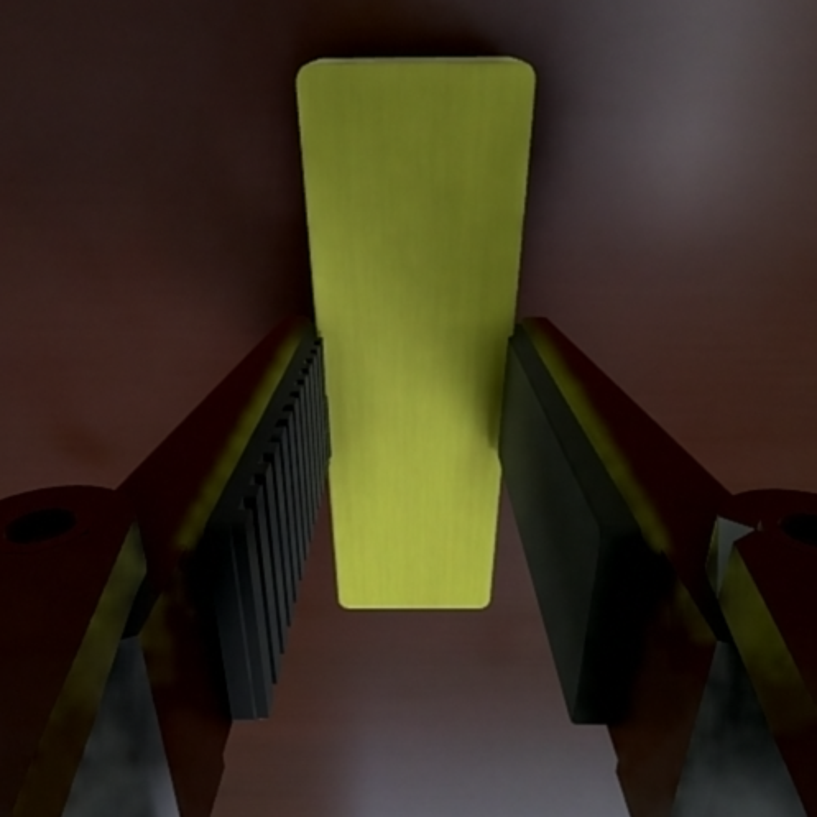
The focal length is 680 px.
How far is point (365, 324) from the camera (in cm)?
9.8
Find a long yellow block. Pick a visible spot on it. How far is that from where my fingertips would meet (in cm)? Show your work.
Where the fingertips would meet: at (414, 384), depth: about 11.0 cm
Long yellow block: at (429, 152), depth: about 8.5 cm
Forward = object depth - fingertip depth = 8.5 - 11.0 = -2.5 cm
Right of the fingertips: about 0.1 cm
Down from the fingertips: about -2.6 cm
Straight-line distance = sqrt(forward^2 + right^2 + down^2) = sqrt((-2.5)^2 + 0.1^2 + (-2.6)^2) = 3.6 cm
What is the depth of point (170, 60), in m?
0.10
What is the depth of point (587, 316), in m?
0.12
